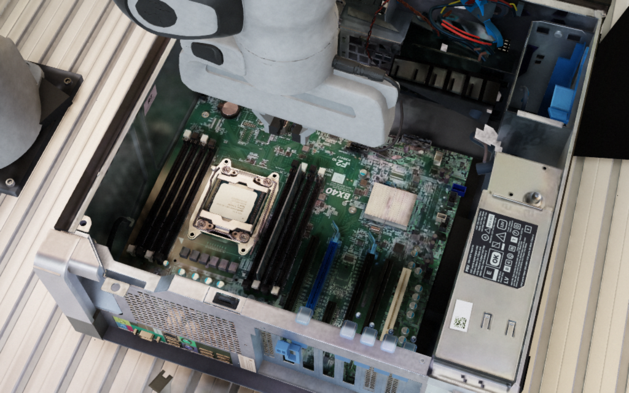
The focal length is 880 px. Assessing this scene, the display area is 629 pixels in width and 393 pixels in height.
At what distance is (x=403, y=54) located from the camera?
3.088 feet

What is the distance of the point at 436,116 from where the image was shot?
1006 mm

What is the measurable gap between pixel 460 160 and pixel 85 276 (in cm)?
43.0

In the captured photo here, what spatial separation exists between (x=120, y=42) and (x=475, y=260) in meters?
0.562

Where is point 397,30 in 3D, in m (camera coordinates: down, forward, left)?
(-0.180, 0.949, -0.089)

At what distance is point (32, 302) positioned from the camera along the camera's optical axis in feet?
2.975

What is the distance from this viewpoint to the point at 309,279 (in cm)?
89.6

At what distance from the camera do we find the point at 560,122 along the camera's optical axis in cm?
81.9

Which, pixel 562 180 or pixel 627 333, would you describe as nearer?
pixel 562 180

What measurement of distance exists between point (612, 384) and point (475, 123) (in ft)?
1.054

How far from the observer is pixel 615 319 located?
0.894 metres

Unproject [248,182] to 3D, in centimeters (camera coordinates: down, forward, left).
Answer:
(-1.5, 94.2, 7.1)

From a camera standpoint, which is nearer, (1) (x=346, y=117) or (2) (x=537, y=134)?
(1) (x=346, y=117)

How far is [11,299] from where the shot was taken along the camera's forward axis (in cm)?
90.9

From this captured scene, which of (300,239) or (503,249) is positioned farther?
(300,239)

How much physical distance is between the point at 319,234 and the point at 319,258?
0.089 feet

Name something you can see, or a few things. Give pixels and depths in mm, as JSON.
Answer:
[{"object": "ram stick", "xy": [284, 210], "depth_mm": 903}, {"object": "cpu", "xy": [231, 206], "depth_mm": 929}]

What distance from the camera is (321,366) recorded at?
2.661ft
